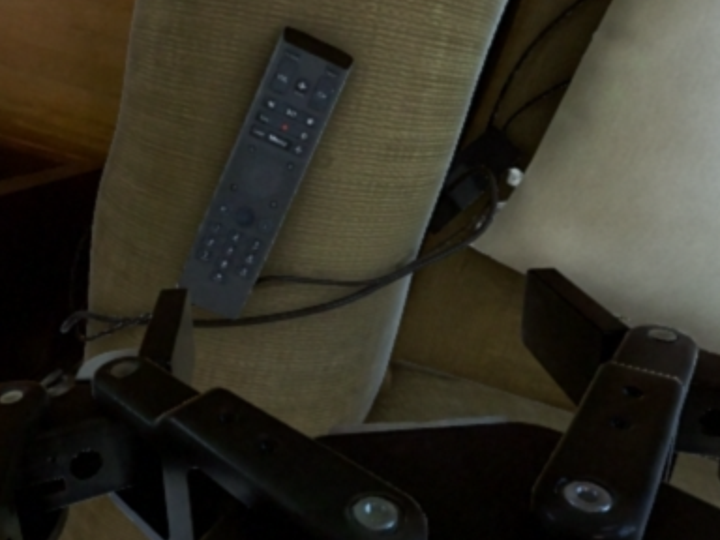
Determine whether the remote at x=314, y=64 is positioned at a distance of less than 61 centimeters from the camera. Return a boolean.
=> True
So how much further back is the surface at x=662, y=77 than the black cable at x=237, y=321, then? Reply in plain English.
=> The surface at x=662, y=77 sits 6.5 centimeters further back.
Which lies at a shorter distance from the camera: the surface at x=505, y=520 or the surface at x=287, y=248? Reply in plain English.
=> The surface at x=505, y=520 is nearer the lens.
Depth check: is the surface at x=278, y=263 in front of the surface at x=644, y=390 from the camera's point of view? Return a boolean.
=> False
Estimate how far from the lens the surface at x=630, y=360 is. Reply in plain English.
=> The surface at x=630, y=360 sits about 11.7 centimeters away.
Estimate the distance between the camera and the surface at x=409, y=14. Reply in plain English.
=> Close to 38.0 centimeters.
